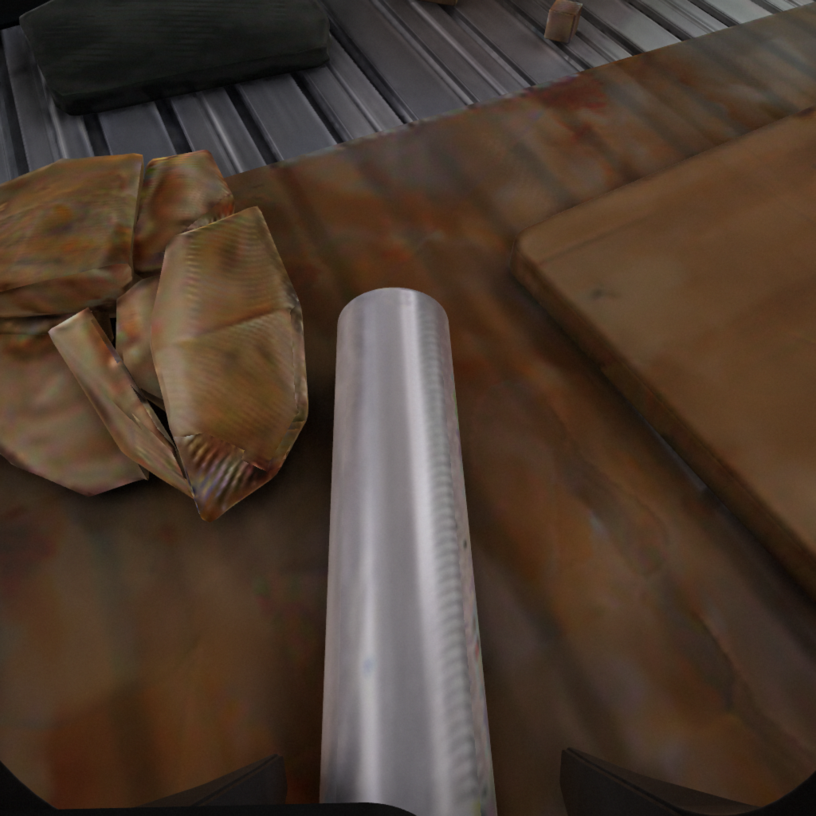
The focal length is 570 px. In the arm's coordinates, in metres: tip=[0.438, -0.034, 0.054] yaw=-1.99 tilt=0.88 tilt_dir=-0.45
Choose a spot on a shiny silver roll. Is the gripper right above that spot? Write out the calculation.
Shiny silver roll: at (409, 586)
Spot straight below the gripper: (421, 766)
Gap right in the picture ≈ -0.003 m
Gap up in the picture ≈ 0.038 m
Picture right, in the arm's axes = (cos(yaw), sin(yaw)) = (cos(-1.99), sin(-1.99)) = (-0.407, -0.913)
Picture up, in the arm's axes = (-sin(yaw), cos(yaw)) = (0.913, -0.407)
Move = gap right × picture right + gap up × picture up = -0.003 × (-0.407, -0.913) + 0.038 × (0.913, -0.407) = (0.036, -0.013) m
Target = tip + move = (0.438, -0.034) + (0.036, -0.013) = (0.474, -0.047) m
Distance to move = √(0.036² + (-0.013)²) = 0.038 m
Lined up (within 0.02 m)? 0.038 ≥ 0.02, so no
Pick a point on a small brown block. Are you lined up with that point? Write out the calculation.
Small brown block: at (562, 13)
Spot straight below the gripper: (421, 766)
Gap right in the picture ≈ 0.099 m
Gap up in the picture ≈ 0.388 m
Picture right, in the arm's axes = (cos(yaw), sin(yaw)) = (cos(-1.99), sin(-1.99)) = (-0.407, -0.913)
Picture up, in the arm's axes = (-sin(yaw), cos(yaw)) = (0.913, -0.407)
Move = gap right × picture right + gap up × picture up = 0.099 × (-0.407, -0.913) + 0.388 × (0.913, -0.407) = (0.314, -0.248) m
Target = tip + move = (0.438, -0.034) + (0.314, -0.248) = (0.752, -0.282) m
Distance to move = √(0.314² + (-0.248)²) = 0.400 m
Lined up (within 0.02 m)? 0.400 ≥ 0.02, so no
